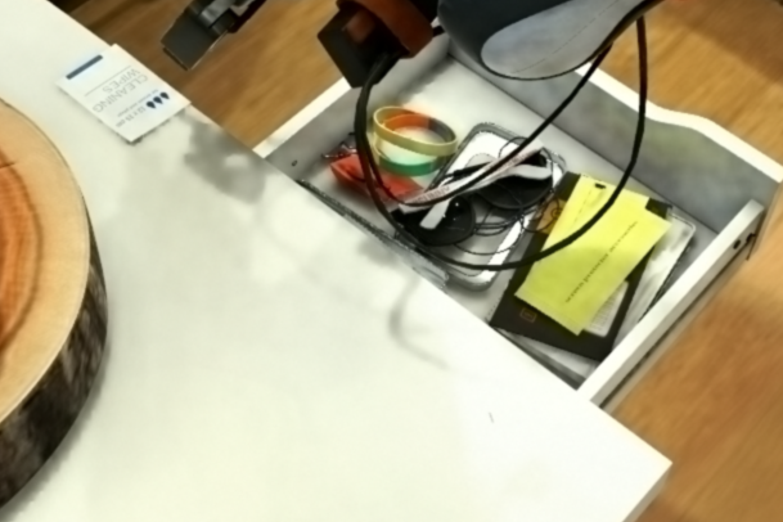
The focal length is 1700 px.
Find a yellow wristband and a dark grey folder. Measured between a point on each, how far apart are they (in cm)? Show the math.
Yellow wristband: at (436, 148), depth ≈ 132.4 cm
Dark grey folder: at (610, 316), depth ≈ 126.8 cm
Gap in the image plane ≈ 18.4 cm
Depth gap = 132.4 - 126.8 = 5.6 cm
Straight-line distance = √(gap in the image plane² + depth gap²) = √(18.4² + 5.6²) = 19.2 cm
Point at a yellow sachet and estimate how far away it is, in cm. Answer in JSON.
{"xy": [580, 196], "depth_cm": 133.7}
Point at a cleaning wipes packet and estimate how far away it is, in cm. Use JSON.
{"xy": [138, 107], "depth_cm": 115.8}
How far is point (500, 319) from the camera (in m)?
1.260
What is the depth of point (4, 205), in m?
1.009
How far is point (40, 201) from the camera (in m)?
1.017
